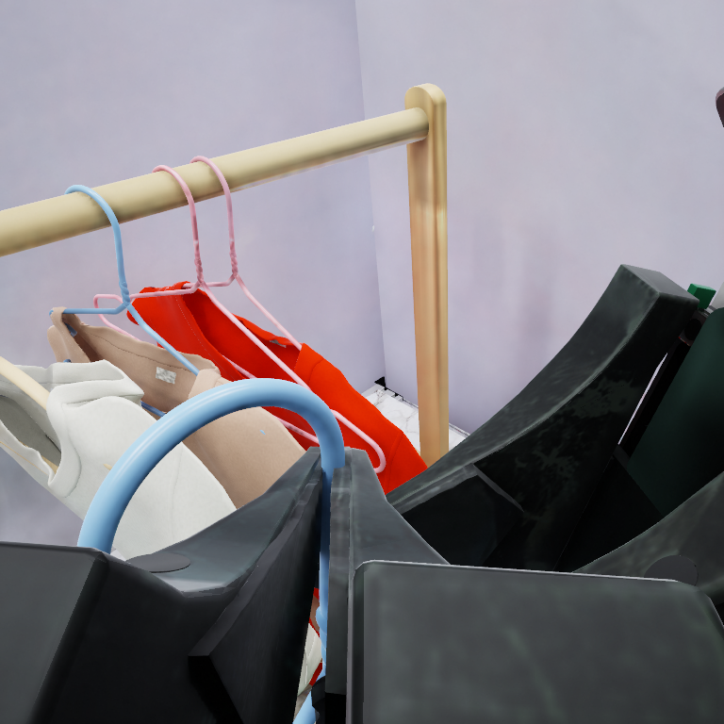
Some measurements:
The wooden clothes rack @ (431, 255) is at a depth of 66.3 cm.
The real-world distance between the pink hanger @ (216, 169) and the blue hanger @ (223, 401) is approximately 42.6 cm.
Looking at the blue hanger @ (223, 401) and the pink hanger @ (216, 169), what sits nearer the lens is the blue hanger.
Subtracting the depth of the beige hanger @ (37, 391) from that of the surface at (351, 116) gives 51.2 cm.
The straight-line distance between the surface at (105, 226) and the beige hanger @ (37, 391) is 13.4 cm.
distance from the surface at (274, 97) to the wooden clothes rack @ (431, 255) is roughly 36.8 cm
